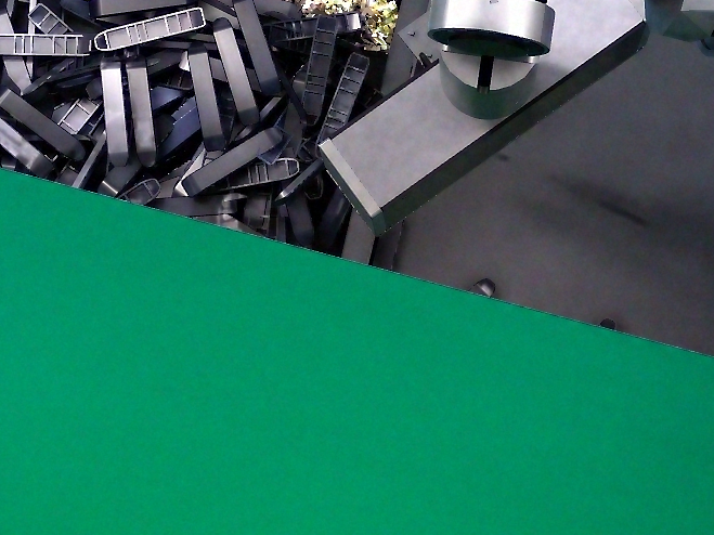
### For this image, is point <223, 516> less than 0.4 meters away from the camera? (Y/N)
N

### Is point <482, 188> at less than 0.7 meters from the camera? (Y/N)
N

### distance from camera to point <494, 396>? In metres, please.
Roughly 1.05 meters from the viewpoint.

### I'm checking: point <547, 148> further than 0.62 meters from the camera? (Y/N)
Y

